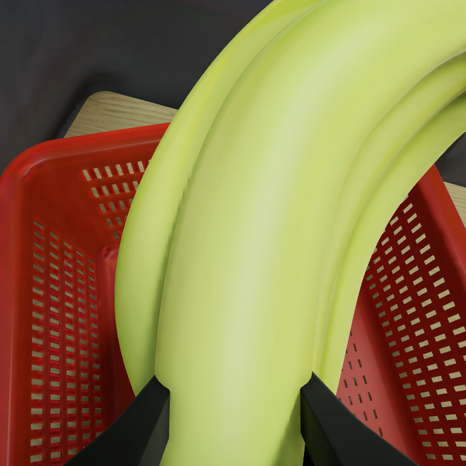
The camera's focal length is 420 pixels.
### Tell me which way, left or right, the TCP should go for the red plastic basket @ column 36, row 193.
left

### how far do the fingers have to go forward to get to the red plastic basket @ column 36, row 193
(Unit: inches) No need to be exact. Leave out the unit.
7

